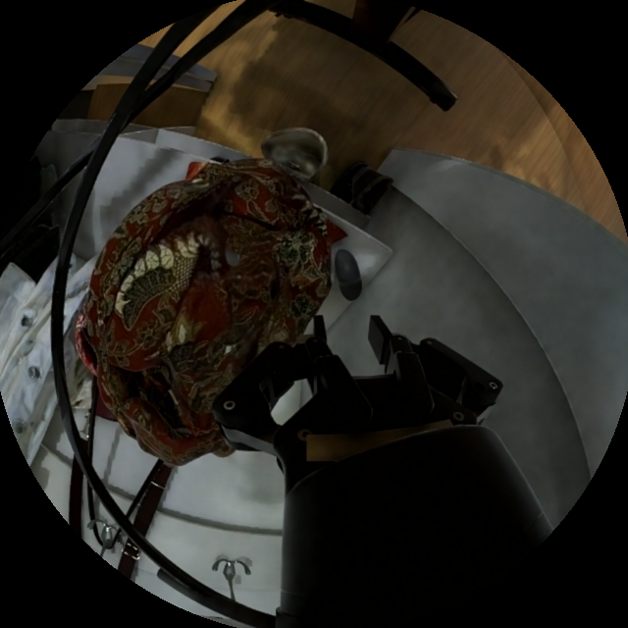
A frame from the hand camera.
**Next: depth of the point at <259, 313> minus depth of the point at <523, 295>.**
15.3 cm.

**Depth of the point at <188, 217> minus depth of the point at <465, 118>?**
-17.3 cm.

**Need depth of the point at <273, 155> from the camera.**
44.8 cm.

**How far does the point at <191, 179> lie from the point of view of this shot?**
29.2 cm.

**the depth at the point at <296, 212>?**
34.6 cm.

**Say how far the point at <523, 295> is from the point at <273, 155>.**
56.7 cm.

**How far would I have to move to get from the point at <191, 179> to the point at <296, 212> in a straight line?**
19.8 cm.

